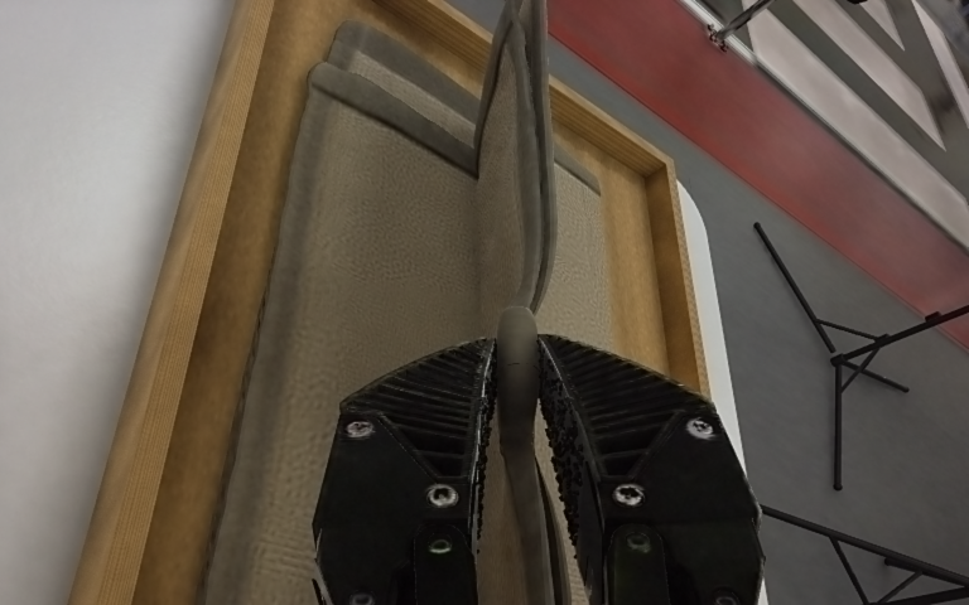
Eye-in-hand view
how much to nudge the hand left or right for the wooden tray wall at column 678, row 338
Answer in centimetres.
=> Right 9.3 cm
how far forward must the claw go to be level with the wooden tray wall at column 678, row 338
Answer in centimetres.
=> Around 19.5 cm
